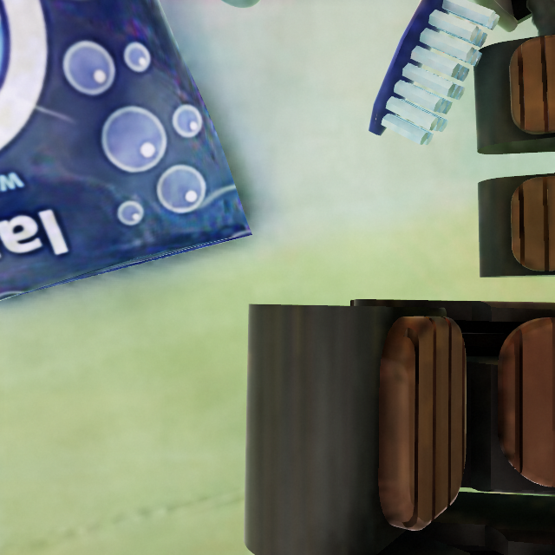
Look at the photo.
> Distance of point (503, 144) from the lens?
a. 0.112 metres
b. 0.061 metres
a
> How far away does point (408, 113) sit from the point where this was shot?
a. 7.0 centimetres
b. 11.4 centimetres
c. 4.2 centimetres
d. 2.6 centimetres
b
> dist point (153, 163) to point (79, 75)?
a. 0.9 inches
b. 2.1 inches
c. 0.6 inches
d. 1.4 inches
d
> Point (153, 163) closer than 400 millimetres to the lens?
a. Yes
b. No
a
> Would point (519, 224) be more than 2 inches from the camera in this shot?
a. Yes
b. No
a
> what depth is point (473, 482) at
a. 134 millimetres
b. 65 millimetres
b
